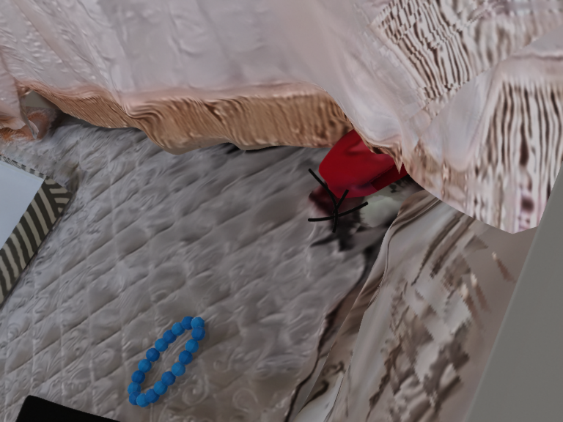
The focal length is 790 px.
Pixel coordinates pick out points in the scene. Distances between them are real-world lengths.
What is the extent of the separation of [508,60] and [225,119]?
0.993 ft

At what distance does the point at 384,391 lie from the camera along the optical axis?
398mm

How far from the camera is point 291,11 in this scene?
19.28 inches

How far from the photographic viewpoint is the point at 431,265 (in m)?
0.418

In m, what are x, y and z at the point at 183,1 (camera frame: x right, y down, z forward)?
(-0.066, -0.142, 0.536)

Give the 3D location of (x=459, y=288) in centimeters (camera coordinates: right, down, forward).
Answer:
(8.5, 3.7, 37.9)

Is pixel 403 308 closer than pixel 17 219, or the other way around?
pixel 403 308

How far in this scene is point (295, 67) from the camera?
54.5cm

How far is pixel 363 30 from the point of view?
425 millimetres

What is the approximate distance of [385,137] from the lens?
1.682ft

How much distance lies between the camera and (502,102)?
0.356m

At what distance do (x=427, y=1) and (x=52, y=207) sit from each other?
0.524 meters

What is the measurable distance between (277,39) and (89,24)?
16.5 centimetres

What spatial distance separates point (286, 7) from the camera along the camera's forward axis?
0.490 m

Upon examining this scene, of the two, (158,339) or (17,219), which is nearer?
(158,339)

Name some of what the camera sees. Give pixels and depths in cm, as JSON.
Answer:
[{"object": "blue beaded bracelet", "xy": [138, 399], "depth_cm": 58.6}]

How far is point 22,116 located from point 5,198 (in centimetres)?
10.1

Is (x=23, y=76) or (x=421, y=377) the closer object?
(x=421, y=377)
